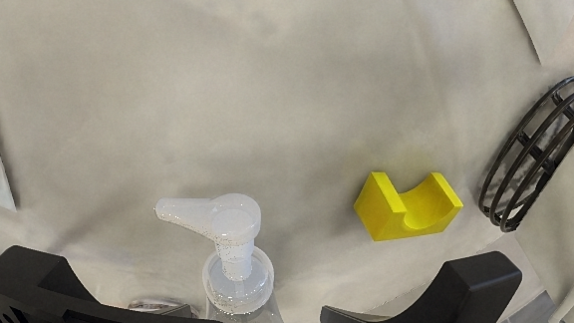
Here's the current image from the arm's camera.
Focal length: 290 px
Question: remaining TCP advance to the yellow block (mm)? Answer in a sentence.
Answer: The fingertips would draw even with the yellow block after a forward move of 41 mm.

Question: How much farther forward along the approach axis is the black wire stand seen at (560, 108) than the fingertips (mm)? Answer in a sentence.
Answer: Projected onto the approach axis, the distance from the fingertips to the black wire stand seen at (560, 108) comes to 20 mm.

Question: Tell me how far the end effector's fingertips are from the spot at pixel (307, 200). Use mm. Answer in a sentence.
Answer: The distance from the fingertips to the spot at pixel (307, 200) is 73 mm.

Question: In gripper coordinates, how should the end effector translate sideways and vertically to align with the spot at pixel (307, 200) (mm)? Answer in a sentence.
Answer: The alignment correction needed for the spot at pixel (307, 200) in the end effector's frame is 31 mm right and 50 mm up.

